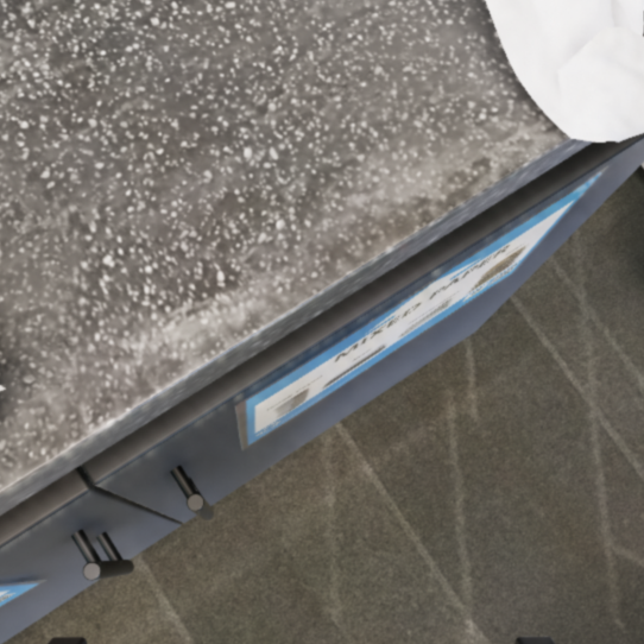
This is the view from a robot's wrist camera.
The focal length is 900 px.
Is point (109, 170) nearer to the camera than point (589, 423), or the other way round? Point (109, 170)
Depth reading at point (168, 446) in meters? 0.526 meters
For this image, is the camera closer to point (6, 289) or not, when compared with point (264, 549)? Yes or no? Yes
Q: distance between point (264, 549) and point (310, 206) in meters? 0.871 meters
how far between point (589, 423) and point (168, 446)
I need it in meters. 0.837 meters
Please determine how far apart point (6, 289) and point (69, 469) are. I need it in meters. 0.074 meters
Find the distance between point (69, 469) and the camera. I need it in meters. 0.351 meters
